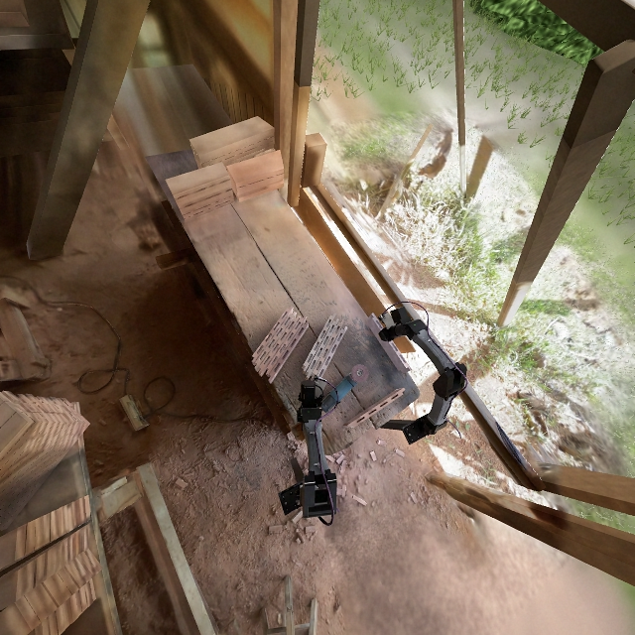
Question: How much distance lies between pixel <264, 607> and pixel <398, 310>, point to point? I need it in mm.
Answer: 1874 millimetres

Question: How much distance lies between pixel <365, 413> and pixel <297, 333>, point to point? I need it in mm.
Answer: 478 millimetres

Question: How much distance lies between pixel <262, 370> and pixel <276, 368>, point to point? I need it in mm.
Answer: 77 millimetres

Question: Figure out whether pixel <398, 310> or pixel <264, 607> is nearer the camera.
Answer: Pixel <398, 310>

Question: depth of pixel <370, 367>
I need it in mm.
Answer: 1279 millimetres

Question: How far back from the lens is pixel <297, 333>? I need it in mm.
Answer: 1201 millimetres

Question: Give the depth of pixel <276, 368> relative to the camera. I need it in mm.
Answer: 1170 millimetres

